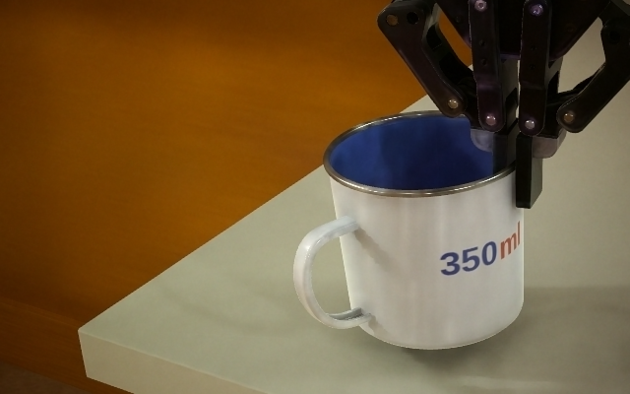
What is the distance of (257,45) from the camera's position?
1.777m

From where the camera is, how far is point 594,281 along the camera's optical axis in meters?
0.822

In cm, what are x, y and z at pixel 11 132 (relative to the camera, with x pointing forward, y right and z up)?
(211.9, -41.2, 8.7)

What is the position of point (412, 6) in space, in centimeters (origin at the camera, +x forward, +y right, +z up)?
(70.8, 4.4, 8.6)

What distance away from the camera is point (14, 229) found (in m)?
2.206

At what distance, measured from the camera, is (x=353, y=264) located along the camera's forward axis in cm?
75.4

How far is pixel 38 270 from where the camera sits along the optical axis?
7.255 feet

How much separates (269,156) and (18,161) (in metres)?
0.460

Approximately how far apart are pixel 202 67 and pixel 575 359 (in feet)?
3.748

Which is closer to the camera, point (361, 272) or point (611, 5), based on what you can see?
point (611, 5)

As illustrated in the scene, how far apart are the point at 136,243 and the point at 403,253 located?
53.39 inches

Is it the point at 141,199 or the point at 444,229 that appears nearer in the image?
the point at 444,229

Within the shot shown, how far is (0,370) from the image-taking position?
231.3 cm

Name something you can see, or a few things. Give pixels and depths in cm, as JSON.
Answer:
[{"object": "white mug", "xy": [449, 244], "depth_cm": 72.3}]

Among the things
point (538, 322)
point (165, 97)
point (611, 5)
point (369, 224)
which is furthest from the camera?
point (165, 97)

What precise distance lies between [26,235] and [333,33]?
0.693 metres

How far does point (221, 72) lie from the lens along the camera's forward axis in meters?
1.829

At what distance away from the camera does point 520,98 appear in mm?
706
